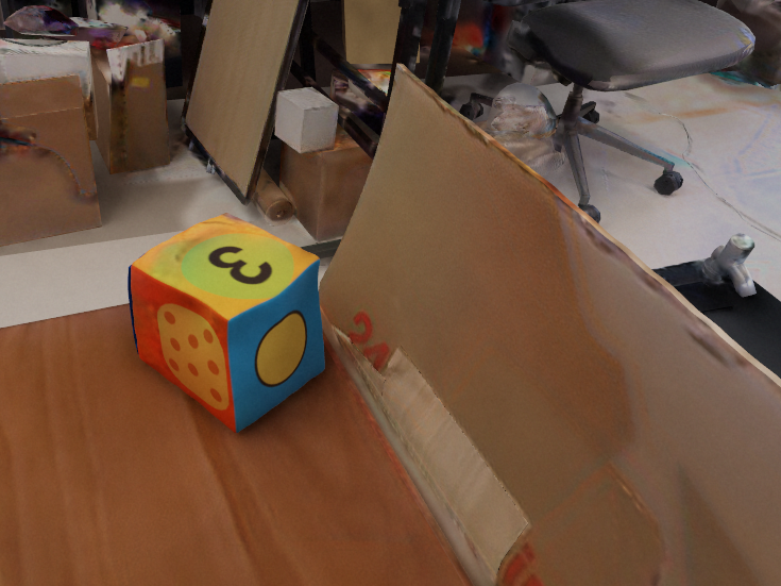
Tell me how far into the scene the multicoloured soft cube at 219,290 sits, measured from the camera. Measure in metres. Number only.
0.370
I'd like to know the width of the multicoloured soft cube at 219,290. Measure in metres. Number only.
0.117
